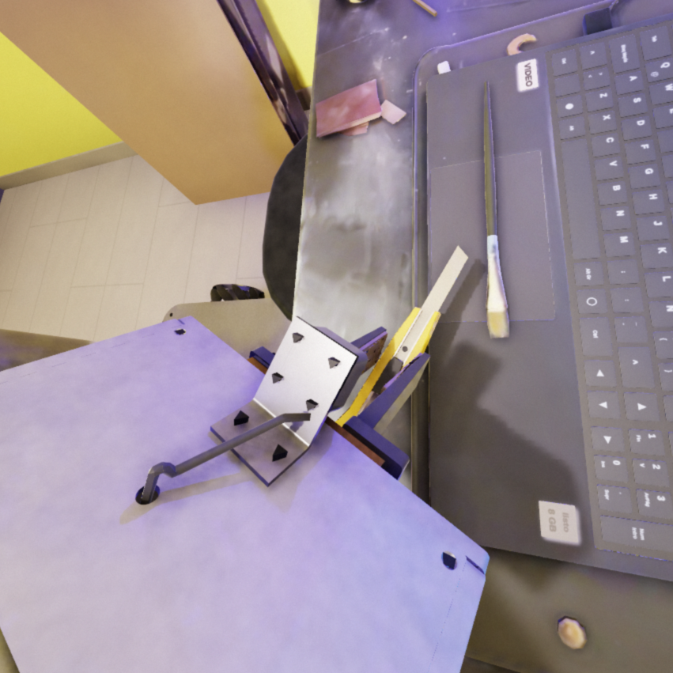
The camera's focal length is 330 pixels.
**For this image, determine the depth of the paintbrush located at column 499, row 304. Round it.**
About 8 in

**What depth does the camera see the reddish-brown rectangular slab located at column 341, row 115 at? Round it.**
About 13 in

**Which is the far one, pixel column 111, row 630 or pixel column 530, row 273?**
Pixel column 530, row 273

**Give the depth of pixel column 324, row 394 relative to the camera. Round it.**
About 4 in

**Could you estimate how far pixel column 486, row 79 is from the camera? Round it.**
About 10 in

